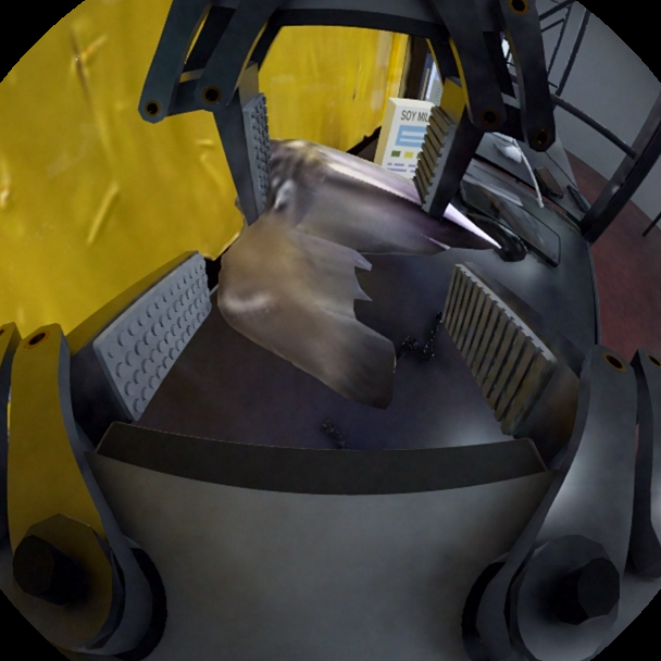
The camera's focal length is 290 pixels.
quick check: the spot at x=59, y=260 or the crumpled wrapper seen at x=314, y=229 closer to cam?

The crumpled wrapper seen at x=314, y=229

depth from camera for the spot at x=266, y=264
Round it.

9 centimeters

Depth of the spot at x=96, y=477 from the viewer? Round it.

2 centimeters

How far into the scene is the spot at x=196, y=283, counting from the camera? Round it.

8 centimeters

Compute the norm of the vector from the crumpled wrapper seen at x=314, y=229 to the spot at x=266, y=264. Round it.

2 centimeters

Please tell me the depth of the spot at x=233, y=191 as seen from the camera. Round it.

26 centimeters

